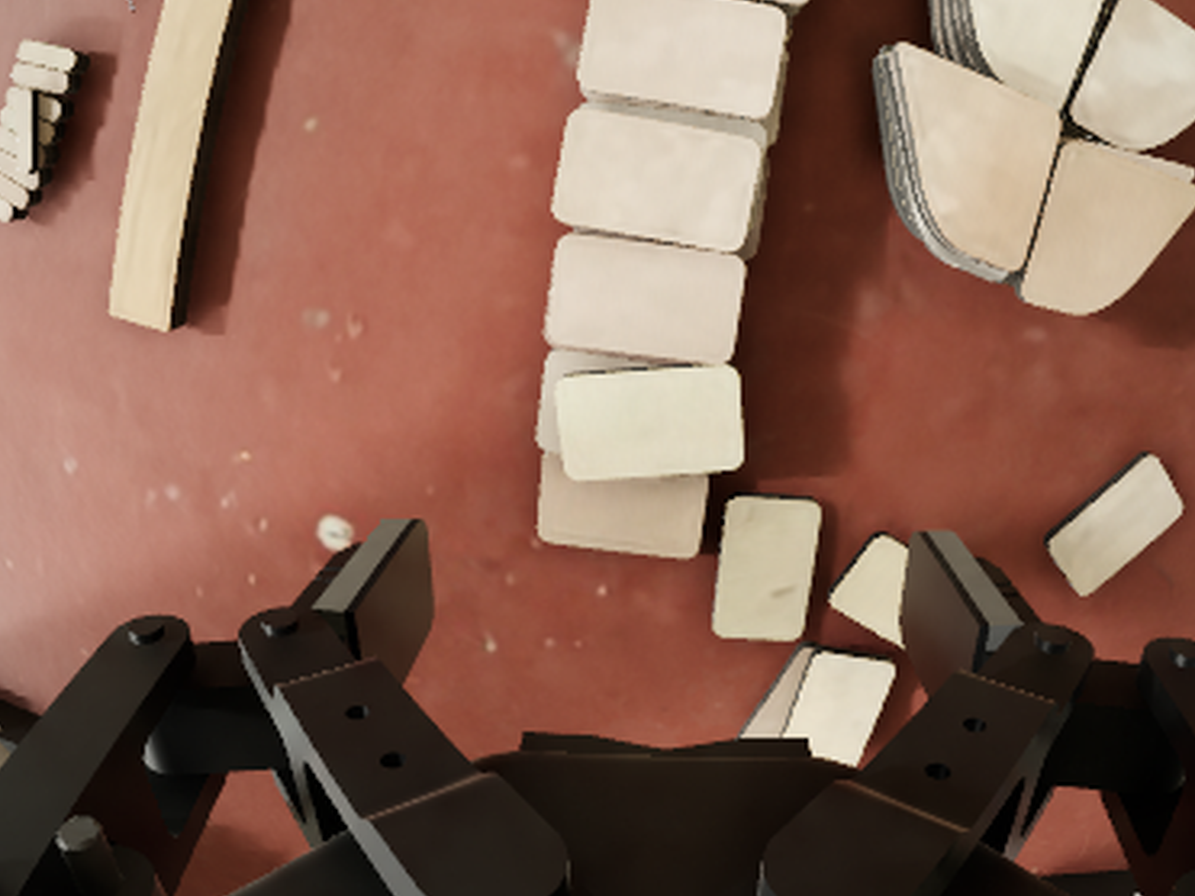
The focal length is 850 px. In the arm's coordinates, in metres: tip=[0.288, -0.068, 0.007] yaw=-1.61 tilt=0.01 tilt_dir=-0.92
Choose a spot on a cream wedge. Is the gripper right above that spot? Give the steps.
Cream wedge: pixel (1006, 17)
Where the gripper would land: (667, 445)
Gap right in the picture ~ 0.079 m
Gap up in the picture ~ 0.113 m
Picture right, in the arm's axes = (cos(yaw), sin(yaw)) = (cos(-1.61), sin(-1.61)) = (-0.039, -0.999)
Picture up, in the arm's axes = (-sin(yaw), cos(yaw)) = (0.999, -0.039)
Move = gap right * picture right + gap up * picture up = 0.079 * (-0.039, -0.999) + 0.113 * (0.999, -0.039) = (0.110, -0.083) m
New position = tip + move = (0.288, -0.068) + (0.110, -0.083) = (0.398, -0.151) m
Length of the move = sqrt(0.110**2 + (-0.083)**2) = 0.138 m
Lined up (within 0.02 m)? 0.138 >= 0.02, so no
